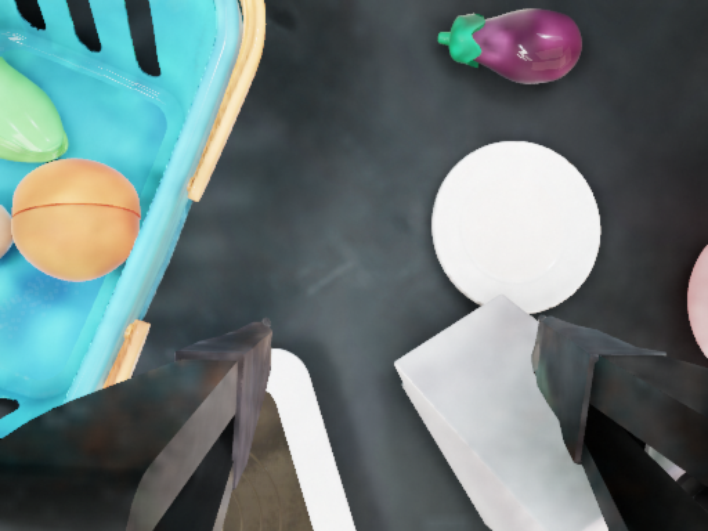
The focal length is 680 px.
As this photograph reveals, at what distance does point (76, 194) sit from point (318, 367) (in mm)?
155

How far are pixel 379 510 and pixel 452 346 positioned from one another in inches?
4.07

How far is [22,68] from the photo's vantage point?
1.209 feet

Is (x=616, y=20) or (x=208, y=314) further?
(x=616, y=20)

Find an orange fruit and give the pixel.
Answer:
[89,249]

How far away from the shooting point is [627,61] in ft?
1.376

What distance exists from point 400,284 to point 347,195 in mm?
59

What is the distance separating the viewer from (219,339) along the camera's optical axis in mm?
132

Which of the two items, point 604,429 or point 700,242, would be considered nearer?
point 604,429

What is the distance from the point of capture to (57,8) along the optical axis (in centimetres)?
33.5

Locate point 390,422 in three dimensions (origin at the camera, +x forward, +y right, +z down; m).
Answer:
(0.384, 0.021, 0.088)

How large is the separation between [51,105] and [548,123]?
11.06 inches

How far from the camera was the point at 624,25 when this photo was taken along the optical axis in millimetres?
421

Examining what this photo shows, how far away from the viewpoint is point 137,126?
1.229 ft

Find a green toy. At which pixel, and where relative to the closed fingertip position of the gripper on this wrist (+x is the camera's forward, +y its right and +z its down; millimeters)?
(13,151), offset (210, -190, -74)

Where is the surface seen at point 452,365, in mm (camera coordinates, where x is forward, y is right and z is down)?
(347, 50, 51)

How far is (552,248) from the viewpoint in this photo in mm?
400

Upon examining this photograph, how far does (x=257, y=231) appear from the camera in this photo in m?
0.382

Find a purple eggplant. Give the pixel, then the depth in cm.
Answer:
(528, 51), 37.0 cm

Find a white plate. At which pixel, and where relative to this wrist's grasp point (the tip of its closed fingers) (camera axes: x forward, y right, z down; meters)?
(495, 239), offset (0.248, 0.071, -0.029)

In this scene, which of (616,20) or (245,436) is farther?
(616,20)
